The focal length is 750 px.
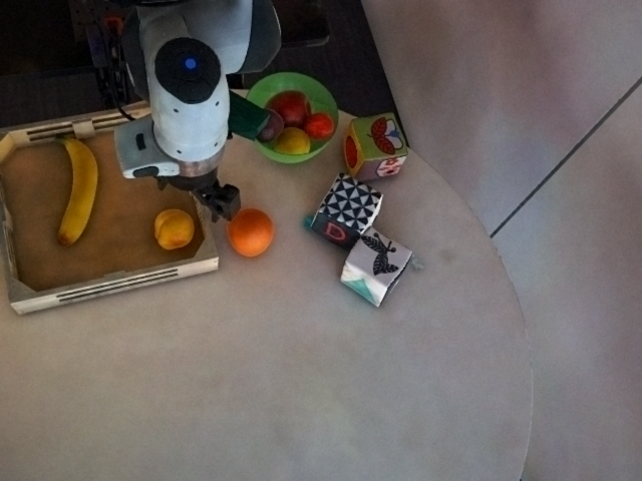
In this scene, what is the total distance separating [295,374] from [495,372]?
0.317m

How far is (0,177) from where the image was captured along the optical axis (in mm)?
1167

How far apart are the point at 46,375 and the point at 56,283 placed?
138 millimetres

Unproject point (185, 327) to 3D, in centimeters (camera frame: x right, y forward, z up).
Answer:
(-20.6, 113.6, -13.1)

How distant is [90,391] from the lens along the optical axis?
42.61 inches

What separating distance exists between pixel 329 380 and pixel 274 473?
6.24 inches

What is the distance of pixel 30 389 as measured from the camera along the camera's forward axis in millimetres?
1071

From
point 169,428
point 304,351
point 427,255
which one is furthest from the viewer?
point 427,255

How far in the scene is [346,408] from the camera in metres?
1.128

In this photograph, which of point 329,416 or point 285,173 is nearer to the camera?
point 329,416

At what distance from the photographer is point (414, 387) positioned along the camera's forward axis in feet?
3.790

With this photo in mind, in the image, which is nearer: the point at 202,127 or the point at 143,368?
the point at 202,127

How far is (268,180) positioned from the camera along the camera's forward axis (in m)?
1.244

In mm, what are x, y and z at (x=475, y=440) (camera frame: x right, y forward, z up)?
(235, 1139, -304)

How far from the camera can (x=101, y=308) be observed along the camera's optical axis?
3.700 ft

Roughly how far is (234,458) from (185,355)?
168 millimetres

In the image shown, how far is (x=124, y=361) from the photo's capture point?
1105 mm
